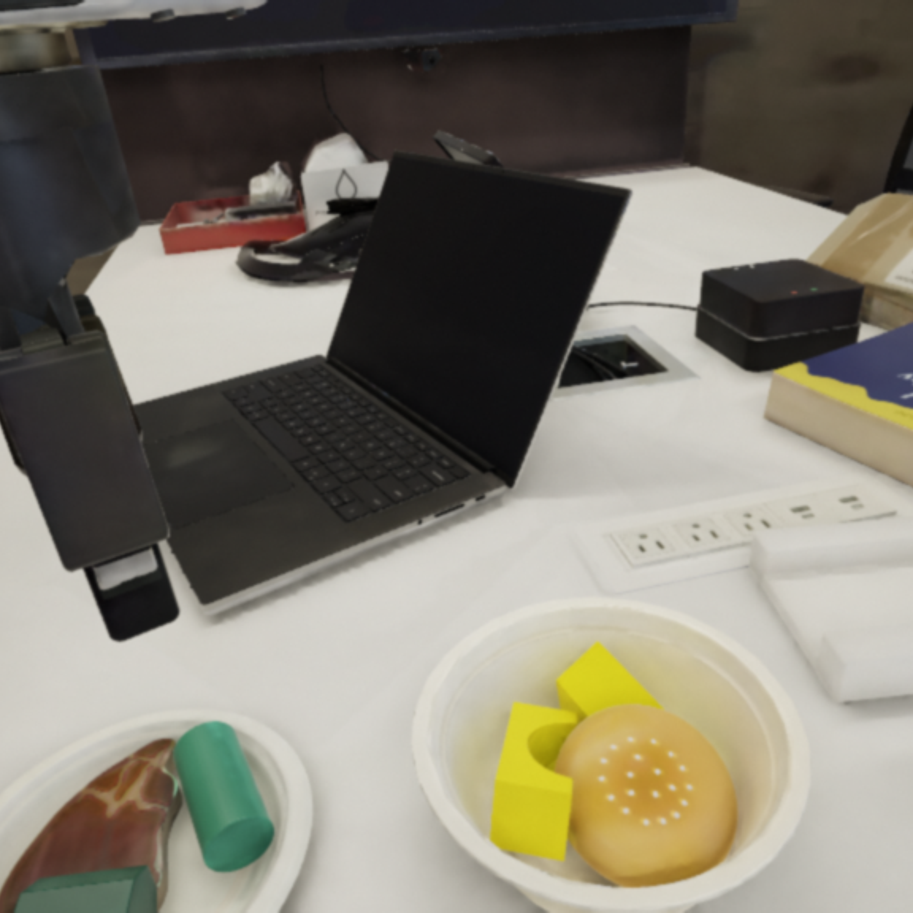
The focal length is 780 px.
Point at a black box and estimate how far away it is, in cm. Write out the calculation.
Position in the image: (764, 322)
Endpoints: (696, 326), (861, 303)
Span in the image = √((861 − 696)² + (326 − 303)²) = 167 px
Real span ≈ 15.6 cm
Distance = focal length × real span ÷ span in the image = 780 × 15.6 ÷ 167 = 72.9 cm
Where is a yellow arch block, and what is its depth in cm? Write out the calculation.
Position in the image: (542, 733)
Endpoints: (525, 854), (542, 707)
Span in the image = √((542 − 525)² + (854 − 707)²) = 148 px
Real span ≈ 6.4 cm
Distance = focal length × real span ÷ span in the image = 780 × 6.4 ÷ 148 = 33.7 cm
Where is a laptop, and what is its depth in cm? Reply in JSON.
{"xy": [357, 452], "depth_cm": 62.2}
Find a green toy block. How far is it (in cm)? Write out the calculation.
Position in the image: (233, 804)
Endpoints: (199, 724), (246, 866)
Span in the image = √((246 − 199)² + (866 − 724)²) = 150 px
Real span ≈ 6.6 cm
Distance = focal length × real span ÷ span in the image = 780 × 6.6 ÷ 150 = 34.3 cm
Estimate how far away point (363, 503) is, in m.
0.556
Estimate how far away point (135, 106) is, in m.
1.475
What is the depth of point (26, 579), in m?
0.525
